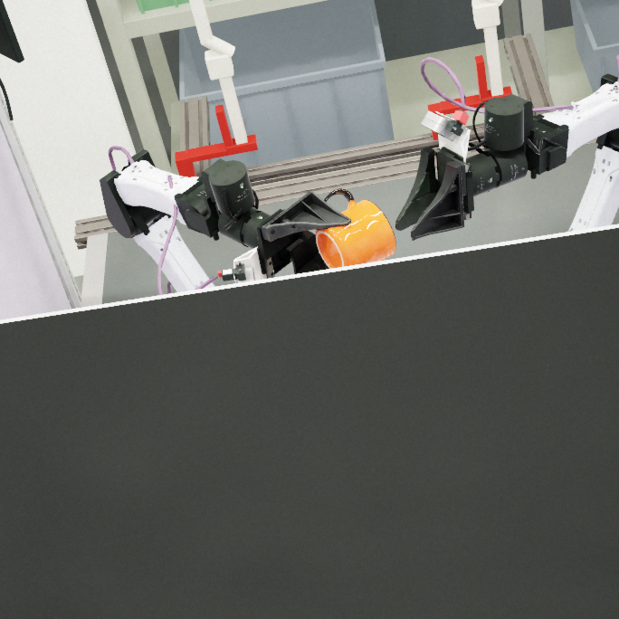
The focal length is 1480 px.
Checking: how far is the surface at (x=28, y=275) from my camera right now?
8.4 feet.
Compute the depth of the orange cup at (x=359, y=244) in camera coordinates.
6.9 feet.
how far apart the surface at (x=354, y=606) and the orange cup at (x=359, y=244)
1.9 feet.
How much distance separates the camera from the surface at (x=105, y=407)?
4.9 feet.
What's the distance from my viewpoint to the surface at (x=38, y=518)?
5.2 feet.
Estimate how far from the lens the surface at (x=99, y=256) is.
9.6 feet.
